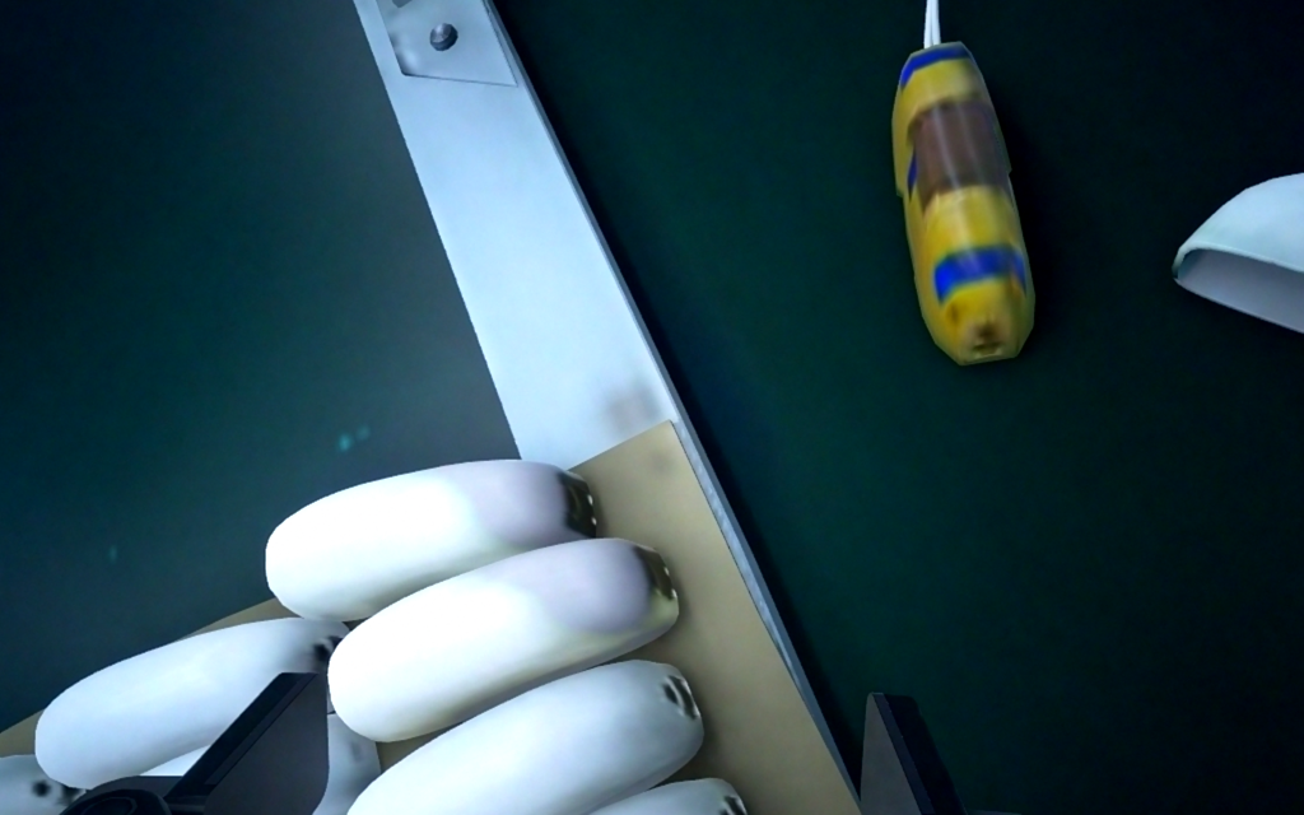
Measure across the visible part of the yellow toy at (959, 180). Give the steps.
Actual size: about 3.3 cm
Edges: (896, 192), (1011, 171)
Size in the image = sqrt((1011 - 896)^2 + (192 - 171)^2) = 117 px
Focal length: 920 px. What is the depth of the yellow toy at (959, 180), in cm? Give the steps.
Depth = focal length * actual size / size in the image = 920 * 3.3 / 117 = 25.9 cm
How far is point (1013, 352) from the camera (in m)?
0.251
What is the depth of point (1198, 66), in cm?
26.7
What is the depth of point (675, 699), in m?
0.219
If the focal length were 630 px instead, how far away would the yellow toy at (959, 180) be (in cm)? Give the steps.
Depth = focal length * actual size / size in the image = 630 * 3.3 / 117 = 17.8 cm
